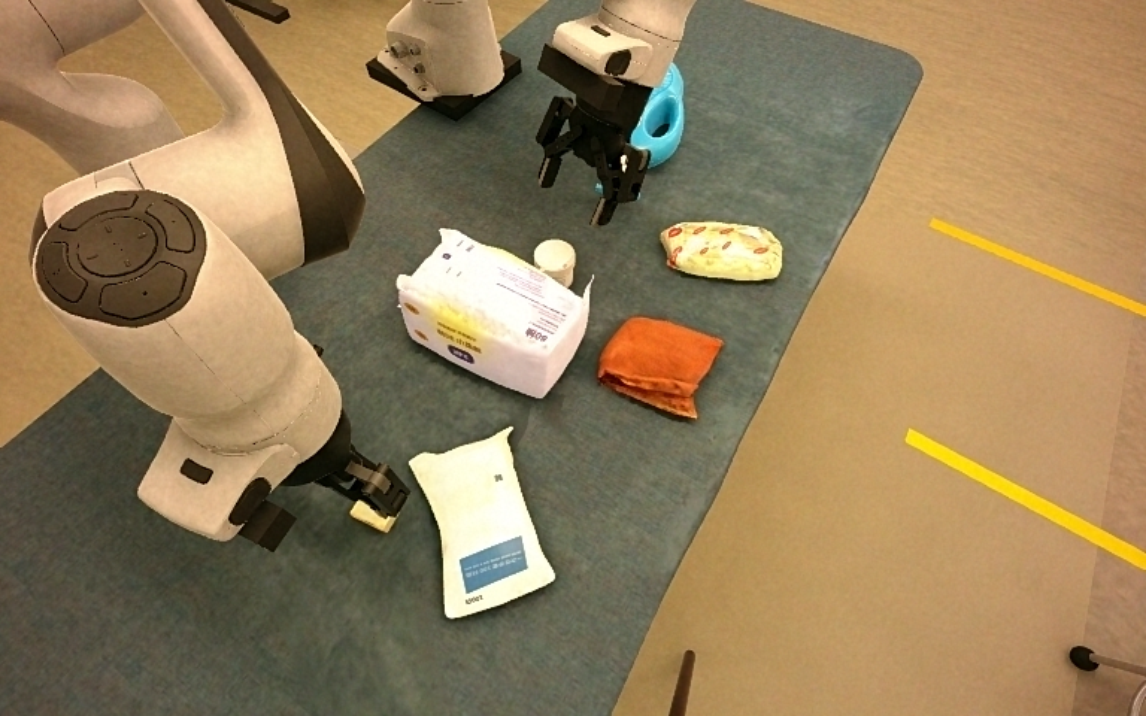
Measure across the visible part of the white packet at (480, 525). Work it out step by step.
Physical span: about 16.7 cm
Edges: (458, 447), (502, 603)
Apparent span = sqrt((502 - 458)^2 + (603 - 447)^2) = 162 px
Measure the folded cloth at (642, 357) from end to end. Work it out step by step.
Physical span: about 11.7 cm
Edges: (607, 345), (702, 378)
Apparent span = sqrt((702 - 607)^2 + (378 - 345)^2) = 101 px
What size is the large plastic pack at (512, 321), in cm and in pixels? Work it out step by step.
Physical span: about 21.9 cm
Edges: (398, 276), (577, 347)
Apparent span = sqrt((577 - 398)^2 + (347 - 276)^2) = 193 px
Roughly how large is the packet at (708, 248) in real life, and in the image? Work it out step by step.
Physical span: about 15.5 cm
Edges: (664, 244), (781, 256)
Apparent span = sqrt((781 - 664)^2 + (256 - 244)^2) = 118 px
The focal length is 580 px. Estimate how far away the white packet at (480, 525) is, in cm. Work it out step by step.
Depth = focal length * physical span / apparent span = 580 * 16.7 / 162 = 59.8 cm
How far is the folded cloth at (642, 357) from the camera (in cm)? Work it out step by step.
Depth = focal length * physical span / apparent span = 580 * 11.7 / 101 = 67.2 cm
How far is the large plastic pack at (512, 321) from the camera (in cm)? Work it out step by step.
Depth = focal length * physical span / apparent span = 580 * 21.9 / 193 = 65.8 cm
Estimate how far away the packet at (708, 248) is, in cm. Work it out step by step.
Depth = focal length * physical span / apparent span = 580 * 15.5 / 118 = 76.2 cm
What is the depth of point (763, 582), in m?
1.282
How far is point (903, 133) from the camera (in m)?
2.078
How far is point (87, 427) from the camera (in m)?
0.662
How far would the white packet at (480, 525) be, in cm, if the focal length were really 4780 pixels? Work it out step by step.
Depth = focal length * physical span / apparent span = 4780 * 16.7 / 162 = 492.8 cm
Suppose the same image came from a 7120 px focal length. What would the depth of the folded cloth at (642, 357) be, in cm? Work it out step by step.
Depth = focal length * physical span / apparent span = 7120 * 11.7 / 101 = 824.8 cm
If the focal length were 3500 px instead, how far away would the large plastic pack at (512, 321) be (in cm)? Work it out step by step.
Depth = focal length * physical span / apparent span = 3500 * 21.9 / 193 = 397.2 cm
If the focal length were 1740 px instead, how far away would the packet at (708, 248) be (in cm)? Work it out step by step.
Depth = focal length * physical span / apparent span = 1740 * 15.5 / 118 = 228.6 cm
